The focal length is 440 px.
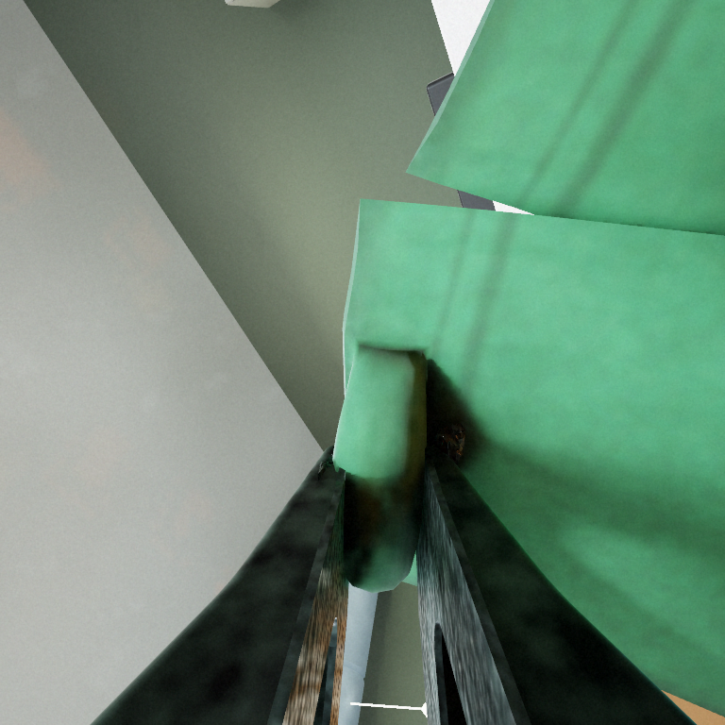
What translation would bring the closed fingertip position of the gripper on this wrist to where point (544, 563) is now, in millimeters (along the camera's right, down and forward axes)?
(27, 16, 0)

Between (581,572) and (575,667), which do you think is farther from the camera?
(581,572)

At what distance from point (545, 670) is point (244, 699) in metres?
0.020

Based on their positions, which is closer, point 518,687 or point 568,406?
point 518,687

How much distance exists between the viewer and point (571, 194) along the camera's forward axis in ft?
0.164

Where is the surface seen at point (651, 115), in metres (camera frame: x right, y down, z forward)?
(0.030, -0.026, 0.046)

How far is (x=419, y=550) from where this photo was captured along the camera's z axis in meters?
0.068

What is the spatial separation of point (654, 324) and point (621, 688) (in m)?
0.036

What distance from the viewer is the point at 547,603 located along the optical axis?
0.116ft

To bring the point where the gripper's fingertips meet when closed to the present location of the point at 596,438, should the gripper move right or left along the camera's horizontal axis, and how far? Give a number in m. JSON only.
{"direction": "right", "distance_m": 0.027}

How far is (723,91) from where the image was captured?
44 millimetres

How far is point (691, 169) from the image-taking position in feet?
0.149

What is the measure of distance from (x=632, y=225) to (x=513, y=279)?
0.045ft

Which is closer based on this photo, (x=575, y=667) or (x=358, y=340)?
(x=575, y=667)

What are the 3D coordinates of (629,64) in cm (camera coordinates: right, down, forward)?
(2.8, -3.1, 4.6)

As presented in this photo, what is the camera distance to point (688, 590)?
0.064 metres

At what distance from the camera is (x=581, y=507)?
0.065 metres

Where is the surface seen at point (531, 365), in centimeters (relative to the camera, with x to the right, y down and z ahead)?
(2.2, 0.0, 5.7)

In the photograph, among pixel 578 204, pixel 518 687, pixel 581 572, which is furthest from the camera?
pixel 581 572

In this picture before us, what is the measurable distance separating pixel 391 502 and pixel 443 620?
1.4 cm

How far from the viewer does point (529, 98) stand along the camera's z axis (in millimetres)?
49

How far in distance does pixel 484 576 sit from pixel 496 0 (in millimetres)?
60

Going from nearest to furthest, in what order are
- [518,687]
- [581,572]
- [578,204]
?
[518,687] → [578,204] → [581,572]

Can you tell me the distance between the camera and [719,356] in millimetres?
48

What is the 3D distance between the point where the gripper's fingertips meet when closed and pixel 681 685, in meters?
0.063

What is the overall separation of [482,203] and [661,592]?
2.507 ft

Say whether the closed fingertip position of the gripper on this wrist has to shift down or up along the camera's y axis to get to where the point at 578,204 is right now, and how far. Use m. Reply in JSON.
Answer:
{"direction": "up", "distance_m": 0.036}
